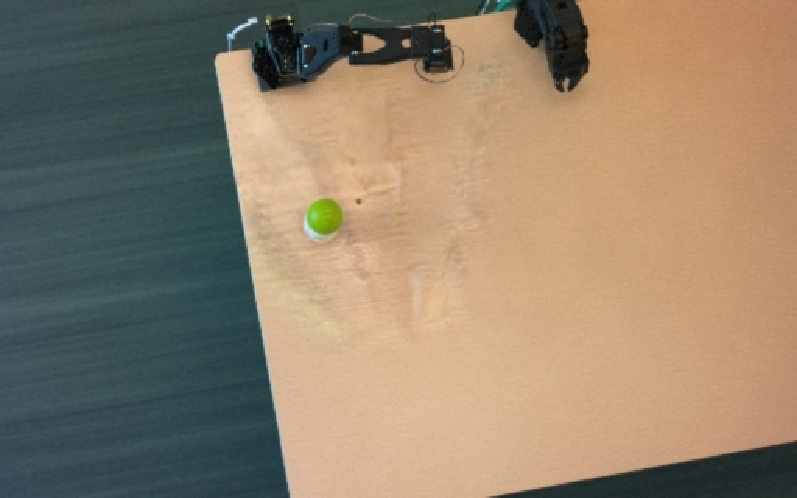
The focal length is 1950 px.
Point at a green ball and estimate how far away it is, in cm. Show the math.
Pixel: (332, 213)
Opposite edges: (311, 230), (337, 203)
Size in the image = sqrt((337 - 311)**2 + (230 - 203)**2) = 37 px
Actual size ~ 6.2 cm
Depth = focal length * actual size / size in the image = 1950 * 6.2 / 37 = 326.8 cm
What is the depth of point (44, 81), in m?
4.079
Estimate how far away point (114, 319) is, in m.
4.024
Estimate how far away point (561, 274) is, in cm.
339.5
